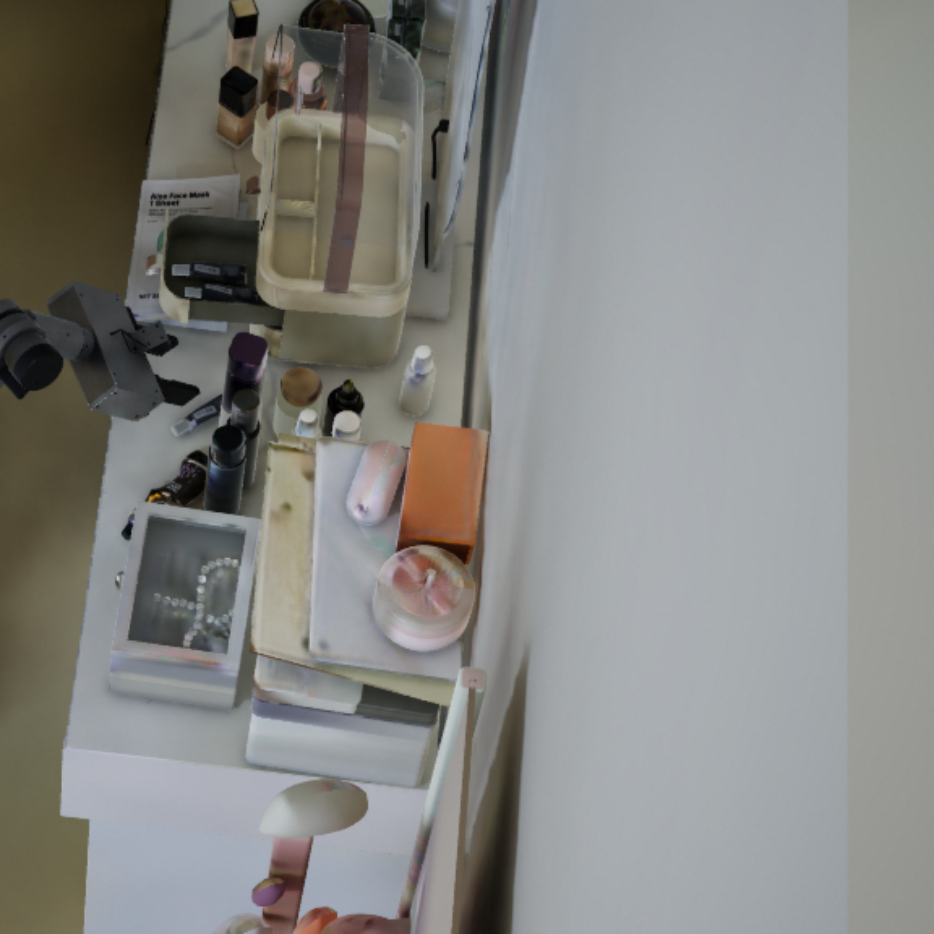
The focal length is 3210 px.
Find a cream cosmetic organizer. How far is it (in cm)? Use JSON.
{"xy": [367, 209], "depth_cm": 350.0}
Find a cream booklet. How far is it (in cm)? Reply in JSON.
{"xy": [291, 628], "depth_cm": 332.2}
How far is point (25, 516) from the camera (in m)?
4.470
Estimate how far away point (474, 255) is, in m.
4.037
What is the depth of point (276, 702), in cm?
333.7
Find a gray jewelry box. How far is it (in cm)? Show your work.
Location: (214, 569)
Edges: (169, 679), (194, 509)
Size in the image = sqrt((194 - 169)**2 + (679 - 509)**2) = 172 px
True size ~ 19.6 cm
Depth = focal length * true size / size in the image = 3210 * 19.6 / 172 = 365.8 cm
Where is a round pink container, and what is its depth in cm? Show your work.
Location: (435, 629)
Edges: (410, 650), (436, 546)
Size in the image = sqrt((436 - 410)**2 + (650 - 546)**2) = 107 px
True size ~ 11.0 cm
Depth = focal length * true size / size in the image = 3210 * 11.0 / 107 = 330.0 cm
